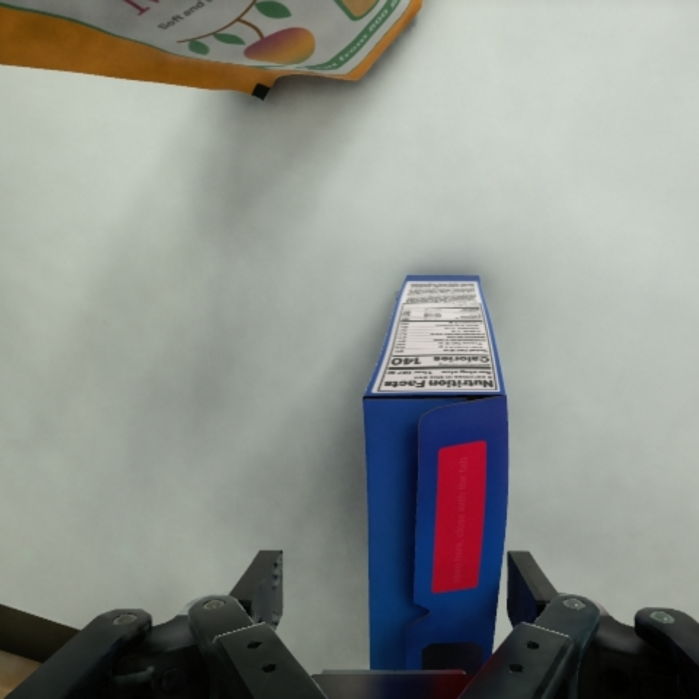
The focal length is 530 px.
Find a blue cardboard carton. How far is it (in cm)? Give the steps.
Location: (420, 586)
Edges: (366, 475), (508, 475)
Span in the image = 508 - 366 = 142 px
True span ≈ 4.0 cm
Depth = focal length * true span / span in the image = 530 * 4.0 / 142 = 14.9 cm
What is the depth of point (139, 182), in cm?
27.5
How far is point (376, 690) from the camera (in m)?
0.10
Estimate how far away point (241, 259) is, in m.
0.28
